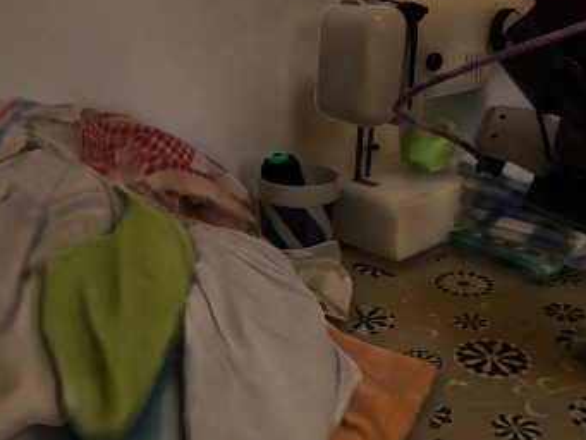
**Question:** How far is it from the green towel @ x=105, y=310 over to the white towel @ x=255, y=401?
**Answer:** It's about 111 millimeters.

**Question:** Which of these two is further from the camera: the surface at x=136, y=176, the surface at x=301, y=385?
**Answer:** Farther: the surface at x=136, y=176

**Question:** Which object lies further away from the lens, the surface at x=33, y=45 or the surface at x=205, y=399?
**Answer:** It's the surface at x=33, y=45.

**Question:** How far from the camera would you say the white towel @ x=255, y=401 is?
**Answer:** The camera is 487 millimeters from the white towel @ x=255, y=401.

